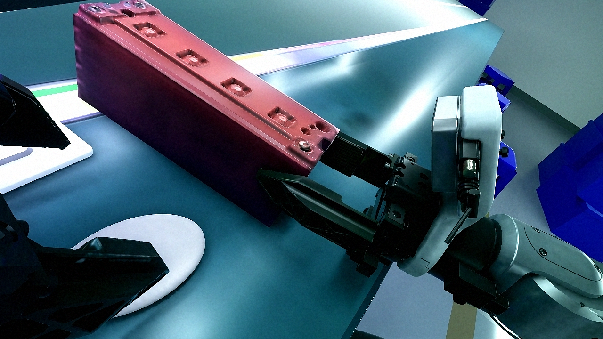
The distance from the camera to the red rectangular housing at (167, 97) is 19.4 centimeters.
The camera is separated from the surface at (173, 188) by 20.8 centimeters.
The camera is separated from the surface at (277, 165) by 18.6 centimeters.
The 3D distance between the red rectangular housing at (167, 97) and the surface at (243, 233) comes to 10.0 centimeters.
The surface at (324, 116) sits 36.5 centimeters from the camera.
